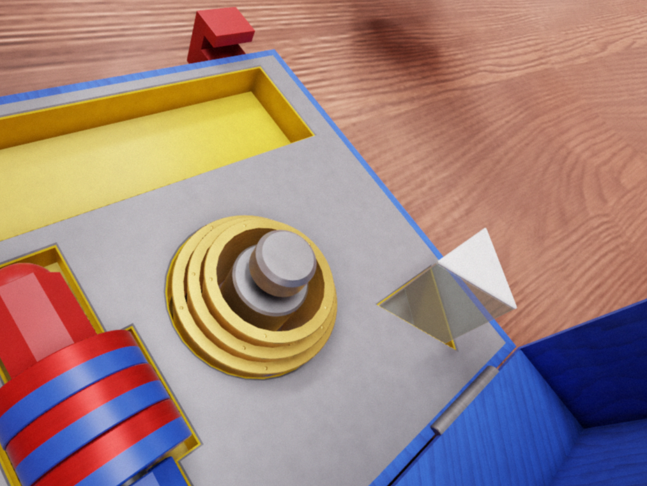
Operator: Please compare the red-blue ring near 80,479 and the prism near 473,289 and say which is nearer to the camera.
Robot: The red-blue ring
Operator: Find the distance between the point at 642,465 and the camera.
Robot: Approximately 142 mm
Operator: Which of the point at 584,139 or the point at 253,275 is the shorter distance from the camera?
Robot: The point at 253,275
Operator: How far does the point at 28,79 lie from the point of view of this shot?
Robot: Approximately 189 mm
